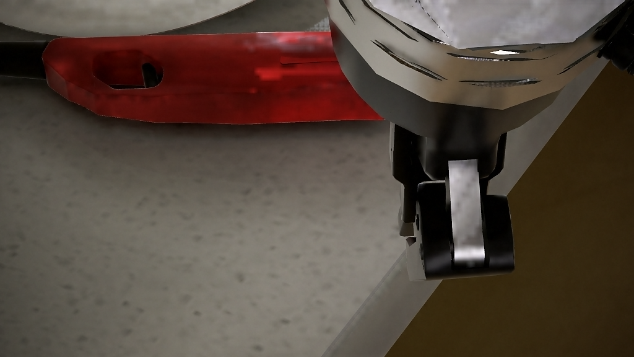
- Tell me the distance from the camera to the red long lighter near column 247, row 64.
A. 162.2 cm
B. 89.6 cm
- B
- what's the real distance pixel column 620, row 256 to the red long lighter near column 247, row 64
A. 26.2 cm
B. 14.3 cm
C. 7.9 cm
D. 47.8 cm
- A
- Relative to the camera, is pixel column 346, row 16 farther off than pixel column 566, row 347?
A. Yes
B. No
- B
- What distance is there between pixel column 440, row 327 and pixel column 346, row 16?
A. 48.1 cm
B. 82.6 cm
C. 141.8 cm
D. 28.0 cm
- A
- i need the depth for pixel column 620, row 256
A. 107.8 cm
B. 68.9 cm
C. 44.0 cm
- A
